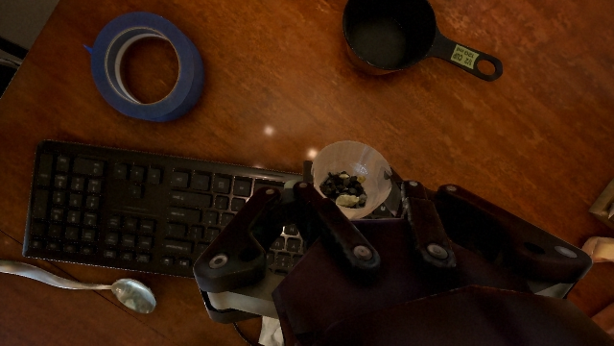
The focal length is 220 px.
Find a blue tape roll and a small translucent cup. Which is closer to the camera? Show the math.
Blue tape roll: pixel (116, 34), depth ≈ 22.7 cm
Small translucent cup: pixel (358, 165), depth ≈ 16.9 cm
Comparison: 16.9 < 22.7
Closer: small translucent cup
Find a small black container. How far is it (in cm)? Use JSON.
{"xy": [386, 35], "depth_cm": 24.9}
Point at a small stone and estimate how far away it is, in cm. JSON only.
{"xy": [351, 199], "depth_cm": 15.8}
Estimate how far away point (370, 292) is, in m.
0.07
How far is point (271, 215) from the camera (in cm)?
11.6
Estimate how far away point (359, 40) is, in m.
0.25
